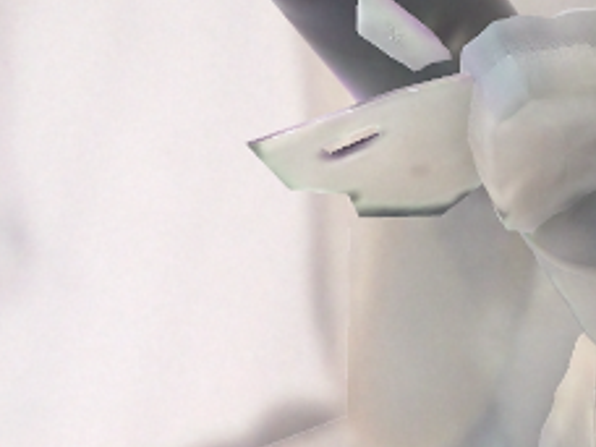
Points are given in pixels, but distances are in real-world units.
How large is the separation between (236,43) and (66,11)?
76 mm

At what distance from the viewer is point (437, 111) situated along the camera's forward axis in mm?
1505

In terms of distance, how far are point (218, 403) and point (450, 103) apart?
21.1cm

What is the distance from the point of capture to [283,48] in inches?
68.46

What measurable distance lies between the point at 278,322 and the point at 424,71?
120mm

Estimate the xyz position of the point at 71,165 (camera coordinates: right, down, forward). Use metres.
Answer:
(-0.082, -0.021, 1.753)

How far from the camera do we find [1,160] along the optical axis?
5.800 feet

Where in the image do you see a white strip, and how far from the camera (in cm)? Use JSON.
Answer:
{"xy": [584, 390], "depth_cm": 160.2}

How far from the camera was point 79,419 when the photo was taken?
1.696 metres

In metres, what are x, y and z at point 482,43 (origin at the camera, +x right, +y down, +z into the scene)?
(0.057, -0.056, 1.504)

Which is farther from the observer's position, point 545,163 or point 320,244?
point 320,244

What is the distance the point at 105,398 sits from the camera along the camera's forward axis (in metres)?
1.696

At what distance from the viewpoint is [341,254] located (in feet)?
5.521

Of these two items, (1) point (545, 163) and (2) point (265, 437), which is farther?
(2) point (265, 437)

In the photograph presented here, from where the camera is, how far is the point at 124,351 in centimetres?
170.3

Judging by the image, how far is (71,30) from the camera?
1784mm

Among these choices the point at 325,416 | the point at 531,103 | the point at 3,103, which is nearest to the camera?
the point at 531,103
